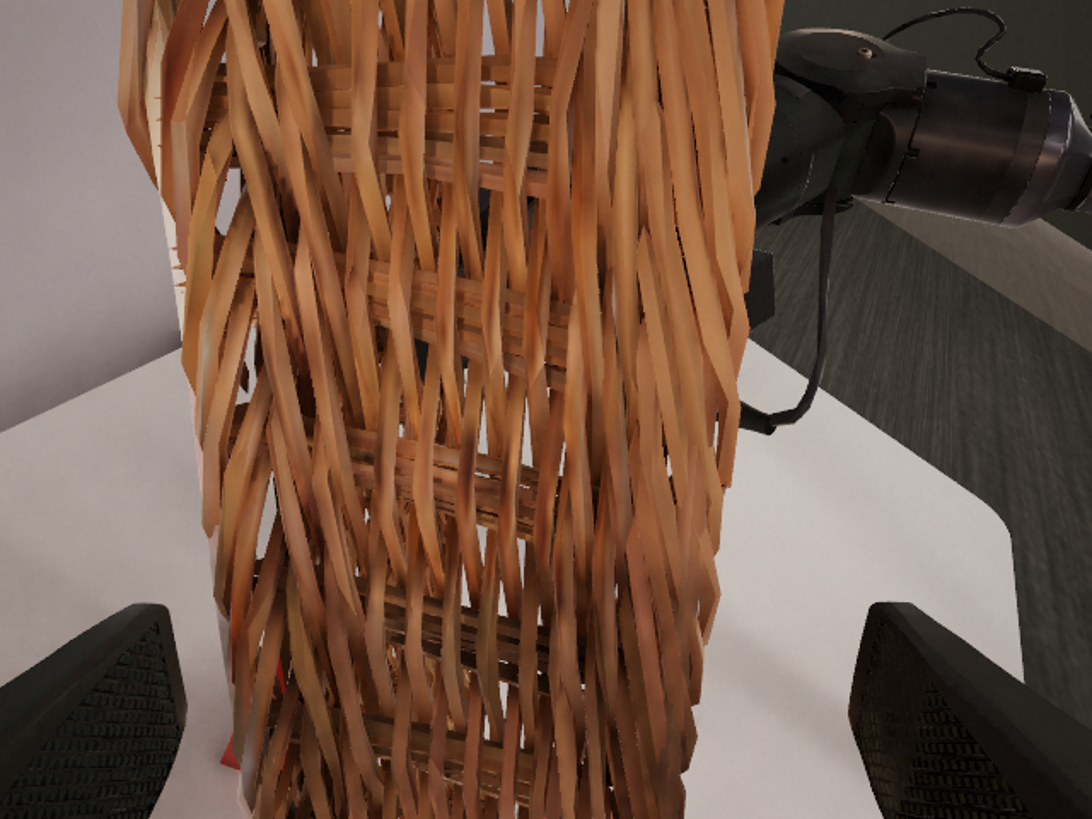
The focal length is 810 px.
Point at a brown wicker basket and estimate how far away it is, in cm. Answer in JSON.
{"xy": [688, 174], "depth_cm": 8.6}
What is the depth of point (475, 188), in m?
0.092
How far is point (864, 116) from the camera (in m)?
0.332
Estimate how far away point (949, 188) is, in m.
0.338
